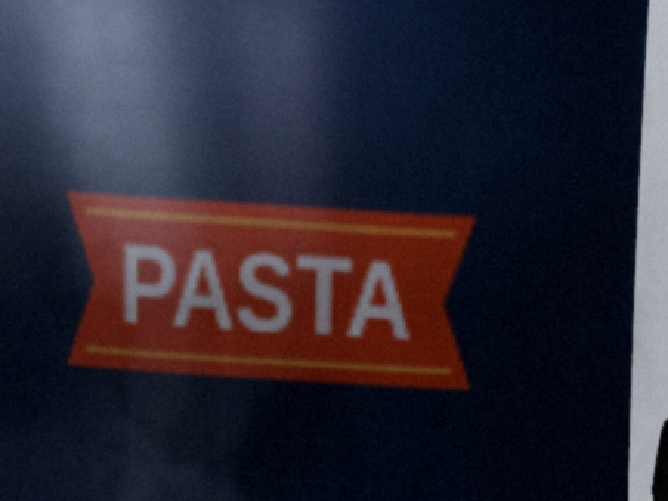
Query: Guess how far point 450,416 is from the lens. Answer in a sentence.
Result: From where the picture was taken, point 450,416 is about 9.1 centimeters away.
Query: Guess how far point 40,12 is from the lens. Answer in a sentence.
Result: From where the picture was taken, point 40,12 is about 8.9 centimeters away.
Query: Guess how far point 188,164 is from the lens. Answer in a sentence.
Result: From where the picture was taken, point 188,164 is about 8.9 centimeters away.
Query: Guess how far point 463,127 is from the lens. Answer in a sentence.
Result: From where the picture was taken, point 463,127 is about 9.0 centimeters away.
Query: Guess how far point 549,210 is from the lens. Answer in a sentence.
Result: From where the picture was taken, point 549,210 is about 9.2 centimeters away.
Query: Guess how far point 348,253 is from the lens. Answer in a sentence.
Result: From where the picture was taken, point 348,253 is about 8.9 centimeters away.
